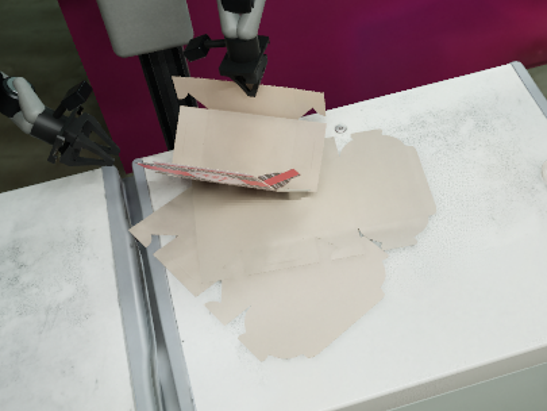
> Camera distance of the irregular beige sheet @ <384, 180>?
1.48m
> Tell me the distance from the viewpoint to pixel <289, 265>.
1.38m
> Find the distance between pixel <18, 333> and the camera.
1.36m
> Depth to pixel <274, 148>, please.
1.50m
